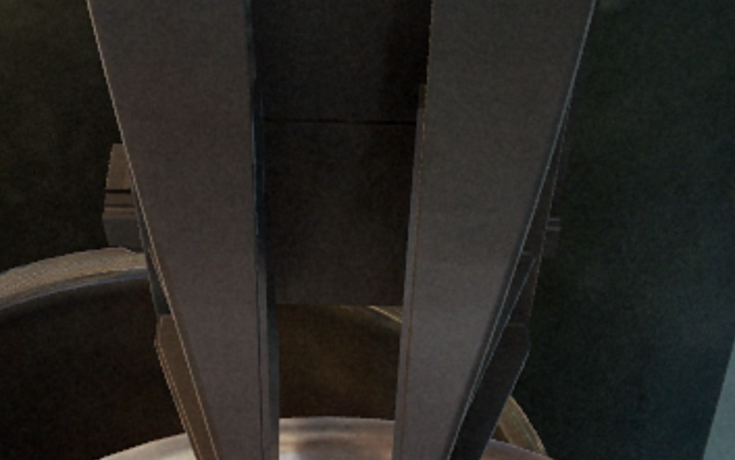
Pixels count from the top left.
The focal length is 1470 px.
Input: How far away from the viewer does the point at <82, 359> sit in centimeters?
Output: roughly 47.0 centimetres
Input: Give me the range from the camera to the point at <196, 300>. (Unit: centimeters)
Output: roughly 20.2 centimetres
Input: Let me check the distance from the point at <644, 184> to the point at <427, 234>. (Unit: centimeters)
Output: roughly 51.7 centimetres
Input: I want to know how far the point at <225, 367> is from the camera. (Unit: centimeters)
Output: roughly 20.3 centimetres
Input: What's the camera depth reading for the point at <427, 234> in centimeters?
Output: roughly 20.0 centimetres
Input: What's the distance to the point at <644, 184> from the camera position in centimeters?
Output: roughly 70.1 centimetres
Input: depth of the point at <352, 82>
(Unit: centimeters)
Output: roughly 21.7 centimetres
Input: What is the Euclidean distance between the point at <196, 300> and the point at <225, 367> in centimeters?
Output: roughly 1.0 centimetres
